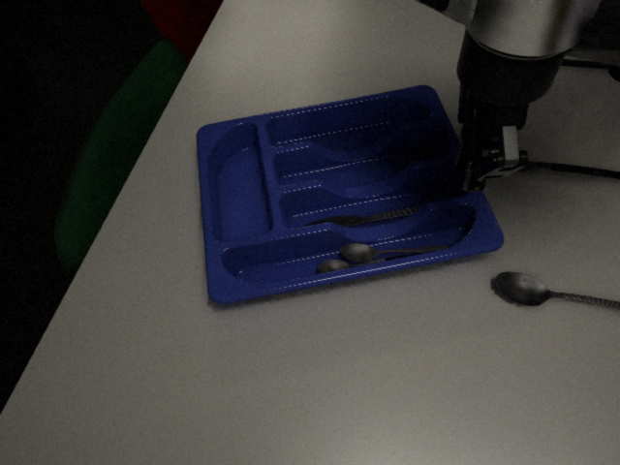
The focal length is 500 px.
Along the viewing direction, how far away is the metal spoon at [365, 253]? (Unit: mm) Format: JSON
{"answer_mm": 621}
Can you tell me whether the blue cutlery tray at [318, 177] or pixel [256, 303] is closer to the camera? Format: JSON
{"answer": "pixel [256, 303]"}
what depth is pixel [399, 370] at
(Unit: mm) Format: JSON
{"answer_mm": 542}
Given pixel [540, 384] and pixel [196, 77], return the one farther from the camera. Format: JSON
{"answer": "pixel [196, 77]"}
